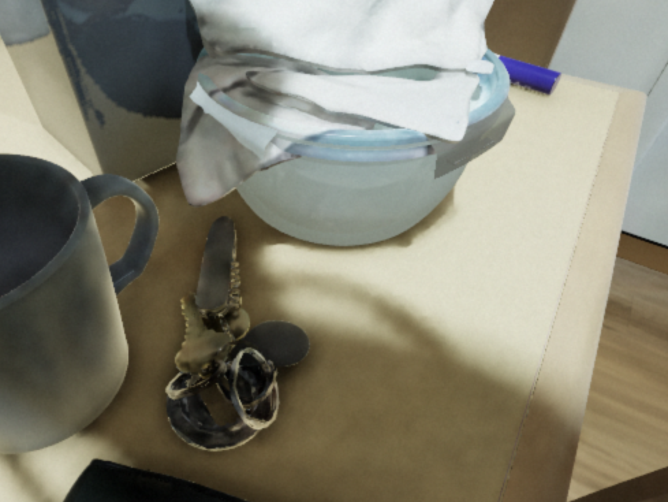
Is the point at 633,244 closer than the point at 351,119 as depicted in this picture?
No

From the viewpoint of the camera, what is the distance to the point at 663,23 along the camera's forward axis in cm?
105.1

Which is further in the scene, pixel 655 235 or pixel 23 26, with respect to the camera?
pixel 655 235

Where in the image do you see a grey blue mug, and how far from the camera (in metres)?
(15,271), 0.200 metres

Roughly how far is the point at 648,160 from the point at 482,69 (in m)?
1.407

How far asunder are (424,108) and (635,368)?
123.9cm

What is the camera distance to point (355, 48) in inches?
9.41

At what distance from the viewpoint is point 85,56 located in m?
0.235

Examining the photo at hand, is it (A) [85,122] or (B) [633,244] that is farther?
(B) [633,244]

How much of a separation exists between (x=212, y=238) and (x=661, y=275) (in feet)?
5.045

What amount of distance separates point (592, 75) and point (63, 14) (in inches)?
47.49

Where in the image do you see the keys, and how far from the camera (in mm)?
(208, 342), 209 mm

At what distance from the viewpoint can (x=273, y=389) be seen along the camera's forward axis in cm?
20.0

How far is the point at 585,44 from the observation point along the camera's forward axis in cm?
112.8

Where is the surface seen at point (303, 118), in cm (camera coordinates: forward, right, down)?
(21.4, -1.5, -6.0)

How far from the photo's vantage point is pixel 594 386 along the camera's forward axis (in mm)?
1150

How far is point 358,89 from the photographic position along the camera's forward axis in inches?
8.38

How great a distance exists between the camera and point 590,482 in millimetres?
985

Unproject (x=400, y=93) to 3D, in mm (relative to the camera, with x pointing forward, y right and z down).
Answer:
(218, 28, -70)
